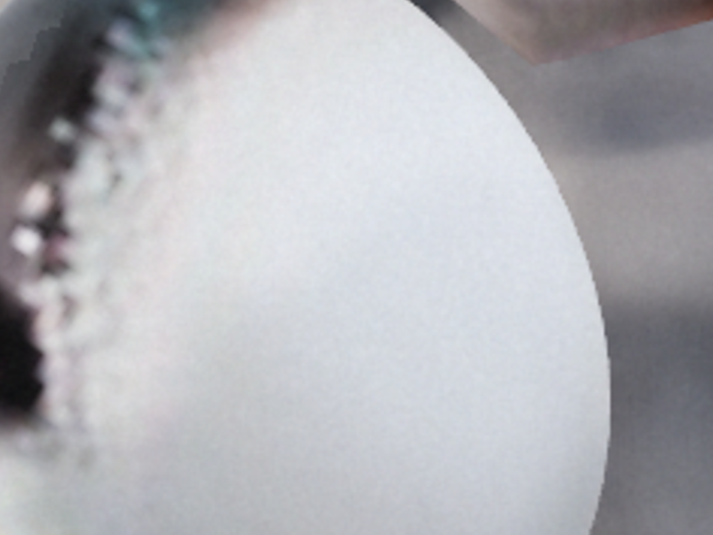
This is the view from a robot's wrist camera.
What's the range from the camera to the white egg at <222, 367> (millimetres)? 89 mm
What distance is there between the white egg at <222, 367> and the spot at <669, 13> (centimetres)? 4.1 cm
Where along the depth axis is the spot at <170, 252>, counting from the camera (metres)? 0.089 m
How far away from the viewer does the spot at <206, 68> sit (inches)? 3.7 in
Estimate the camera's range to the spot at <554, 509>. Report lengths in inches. 3.9 in
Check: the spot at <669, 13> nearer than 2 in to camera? no
